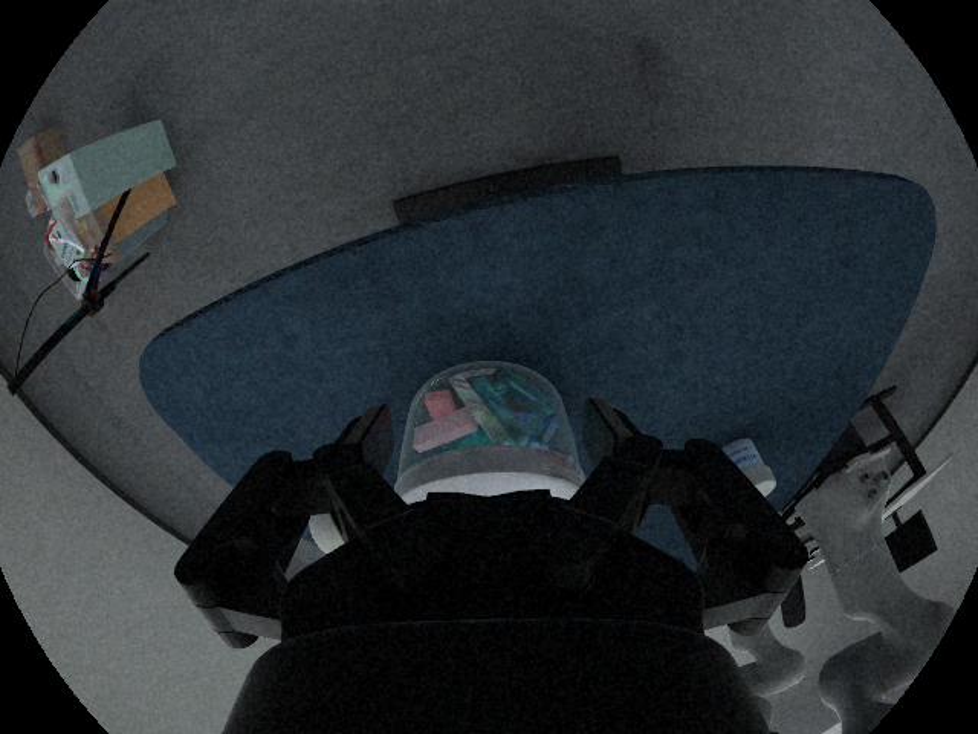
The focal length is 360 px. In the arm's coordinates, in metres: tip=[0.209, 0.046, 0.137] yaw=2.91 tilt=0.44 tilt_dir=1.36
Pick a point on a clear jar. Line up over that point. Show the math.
Clear jar: pixel (526, 415)
Spot straight below the gripper: (484, 344)
Error right in the picture ≈ 0.018 m
Error up in the picture ≈ -0.010 m
Picture right, in the arm's axes = (cos(yaw), sin(yaw)) = (cos(2.91), sin(2.91)) = (-0.973, 0.230)
Picture up, in the arm's axes = (-sin(yaw), cos(yaw)) = (-0.230, -0.973)
Move = error right × picture right + error up × picture up = 0.018 × (-0.973, 0.230) + (-0.010) × (-0.230, -0.973) = (-0.015, 0.014) m
Target = tip + move = (0.209, 0.046) + (-0.015, 0.014) = (0.194, 0.060) m
Length of the move = √((-0.015)² + 0.014²) = 0.021 m
Lined up to begin with (within 0.02 m)? 0.021 ≥ 0.02, so no
